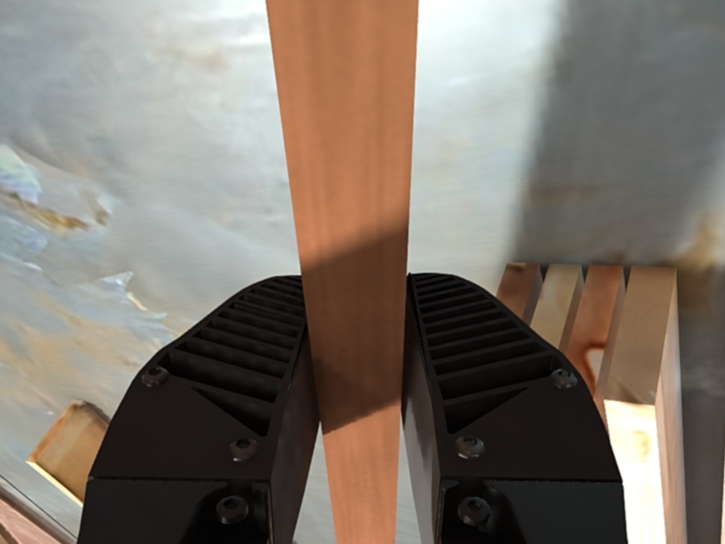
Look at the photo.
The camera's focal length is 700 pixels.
Question: What's the distance from my viewpoint to the surface at (296, 122)?
Answer: Approximately 3.1 in.

Question: What's the range from the camera to the surface at (580, 202)?
Answer: Approximately 9.8 in.

Question: camera to the surface at (450, 252) distance pls
Answer: Approximately 11.6 in.

Question: what is distance of the surface at (542, 55) to the camera
Answer: Approximately 8.5 in.

